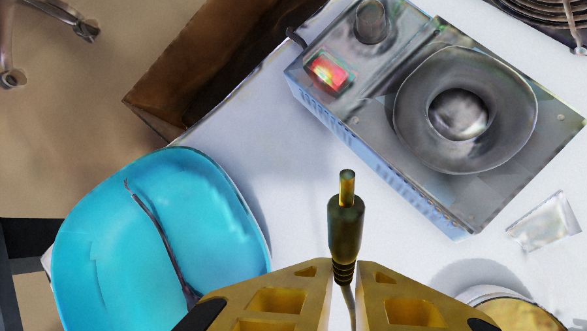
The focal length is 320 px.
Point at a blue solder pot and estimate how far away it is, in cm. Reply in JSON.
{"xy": [420, 84], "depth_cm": 17.1}
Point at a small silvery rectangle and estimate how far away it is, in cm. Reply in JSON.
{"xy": [560, 214], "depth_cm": 19.7}
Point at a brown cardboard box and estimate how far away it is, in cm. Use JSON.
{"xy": [164, 78], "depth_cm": 61.5}
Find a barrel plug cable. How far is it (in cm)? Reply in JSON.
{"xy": [351, 231], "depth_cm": 7.1}
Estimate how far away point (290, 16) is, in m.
0.655
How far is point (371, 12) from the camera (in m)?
0.183
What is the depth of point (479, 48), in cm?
18.6
